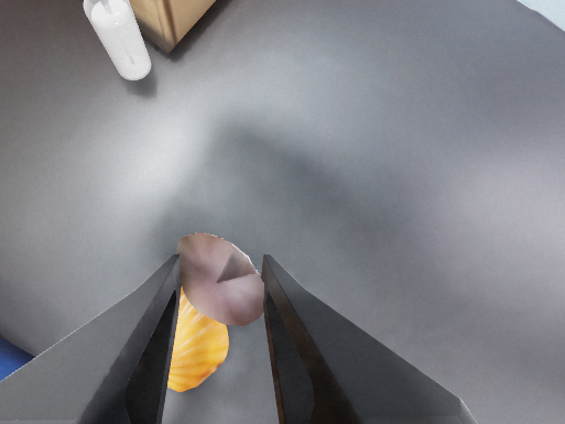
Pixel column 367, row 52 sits 220 millimeters from the camera.
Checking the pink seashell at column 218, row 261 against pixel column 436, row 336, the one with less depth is the pink seashell at column 218, row 261.
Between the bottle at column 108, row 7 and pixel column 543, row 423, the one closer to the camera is the bottle at column 108, row 7.
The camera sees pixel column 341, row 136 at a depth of 206 millimeters.
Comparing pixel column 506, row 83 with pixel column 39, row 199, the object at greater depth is pixel column 506, row 83.
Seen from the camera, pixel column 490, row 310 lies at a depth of 215 millimeters.
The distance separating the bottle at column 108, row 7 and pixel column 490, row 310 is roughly 293 millimeters.
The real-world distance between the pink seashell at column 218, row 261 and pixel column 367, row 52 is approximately 200 millimeters.
